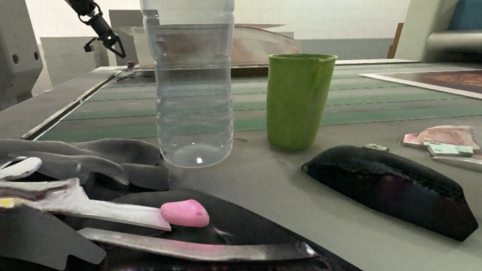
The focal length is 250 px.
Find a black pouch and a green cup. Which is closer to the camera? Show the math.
Black pouch: at (379, 178), depth: about 19.0 cm
Green cup: at (310, 78), depth: about 24.8 cm
Depths: 19.0 < 24.8
Answer: black pouch
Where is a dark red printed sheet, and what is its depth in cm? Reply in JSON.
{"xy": [476, 86], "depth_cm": 61.9}
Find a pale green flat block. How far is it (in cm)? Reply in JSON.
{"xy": [456, 149], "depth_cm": 26.6}
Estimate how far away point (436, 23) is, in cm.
109.5
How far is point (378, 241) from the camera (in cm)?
16.4
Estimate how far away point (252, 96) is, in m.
0.56
